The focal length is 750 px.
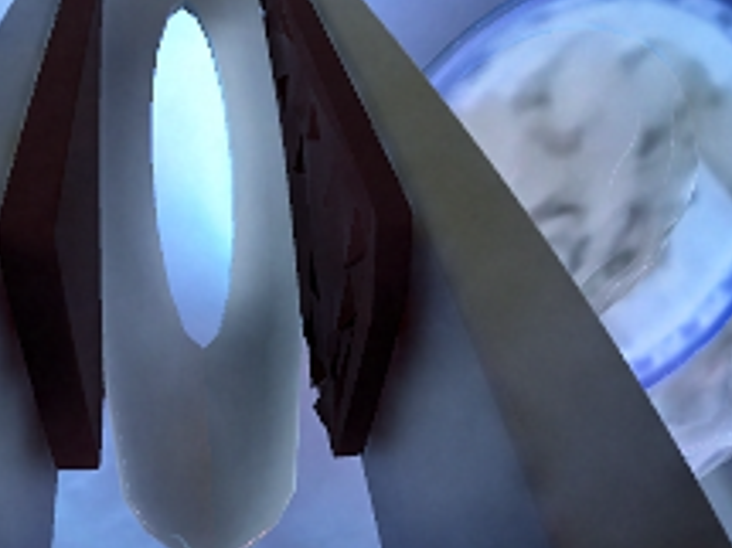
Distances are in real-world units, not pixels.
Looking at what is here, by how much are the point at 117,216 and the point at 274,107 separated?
0.02 meters

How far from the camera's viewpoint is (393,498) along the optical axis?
0.04 m

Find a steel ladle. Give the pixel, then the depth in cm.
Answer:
(212,420), 5.3 cm

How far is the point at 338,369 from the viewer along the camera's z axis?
0.153 feet

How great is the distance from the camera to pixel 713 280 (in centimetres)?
28.0

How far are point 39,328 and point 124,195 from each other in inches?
0.83

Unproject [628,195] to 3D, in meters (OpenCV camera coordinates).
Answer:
(0.088, -0.024, 0.239)

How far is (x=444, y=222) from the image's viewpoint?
36mm

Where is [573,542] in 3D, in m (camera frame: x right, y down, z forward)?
(0.007, 0.009, 0.024)

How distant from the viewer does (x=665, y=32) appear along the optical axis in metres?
0.23

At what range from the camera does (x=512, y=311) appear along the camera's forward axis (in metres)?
0.03

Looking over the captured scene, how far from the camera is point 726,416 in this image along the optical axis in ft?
0.98

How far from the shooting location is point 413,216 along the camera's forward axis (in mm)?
38
